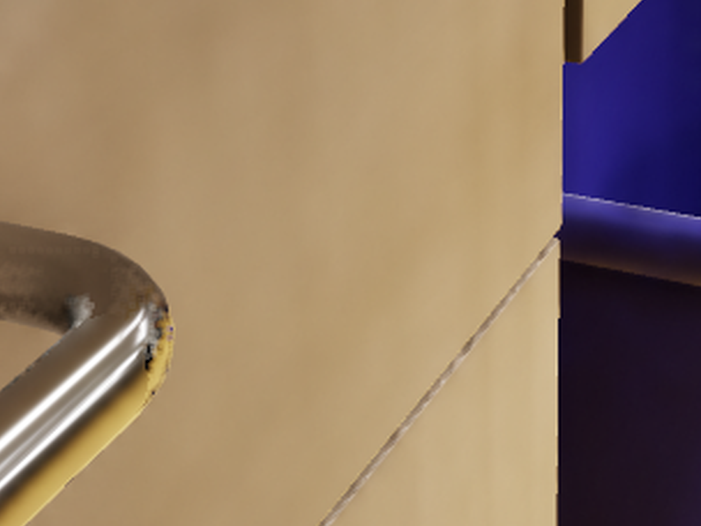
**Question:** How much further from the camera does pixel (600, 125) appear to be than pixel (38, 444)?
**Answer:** ~88.2 cm

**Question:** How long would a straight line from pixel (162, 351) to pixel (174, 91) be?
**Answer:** ~6.3 cm

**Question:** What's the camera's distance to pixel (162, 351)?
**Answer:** ~14.3 cm

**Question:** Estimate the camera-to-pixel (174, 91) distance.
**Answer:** ~20.2 cm

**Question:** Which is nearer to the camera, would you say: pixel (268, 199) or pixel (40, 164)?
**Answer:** pixel (40, 164)

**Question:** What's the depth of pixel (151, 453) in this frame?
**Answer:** ~21.1 cm

